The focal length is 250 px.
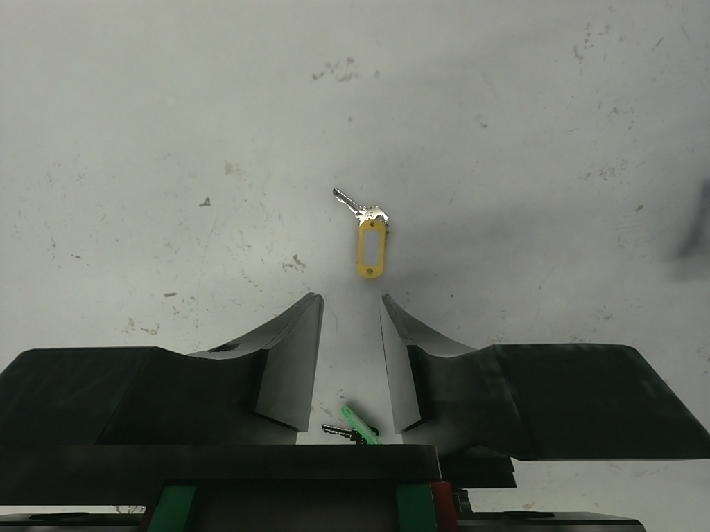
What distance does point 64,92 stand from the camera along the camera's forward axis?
8.87 inches

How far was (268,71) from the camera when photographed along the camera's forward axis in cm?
20.6

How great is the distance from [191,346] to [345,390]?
0.151m

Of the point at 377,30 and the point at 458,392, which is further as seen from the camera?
the point at 377,30

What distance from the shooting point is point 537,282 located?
0.666 ft

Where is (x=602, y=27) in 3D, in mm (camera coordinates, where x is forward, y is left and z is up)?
(181, -178, 172)

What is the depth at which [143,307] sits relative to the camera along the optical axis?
0.239 m

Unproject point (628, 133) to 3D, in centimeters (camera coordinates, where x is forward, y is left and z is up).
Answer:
(18.6, -20.3, 9.8)

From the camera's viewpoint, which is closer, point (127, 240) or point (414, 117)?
point (414, 117)

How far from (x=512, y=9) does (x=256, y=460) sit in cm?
29.2

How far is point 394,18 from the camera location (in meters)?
0.194

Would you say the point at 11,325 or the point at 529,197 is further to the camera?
the point at 11,325

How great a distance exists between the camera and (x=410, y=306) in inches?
8.46

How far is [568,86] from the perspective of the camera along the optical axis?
18.7cm

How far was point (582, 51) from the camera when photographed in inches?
7.24

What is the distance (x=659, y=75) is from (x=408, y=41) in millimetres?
181

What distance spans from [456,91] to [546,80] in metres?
0.065
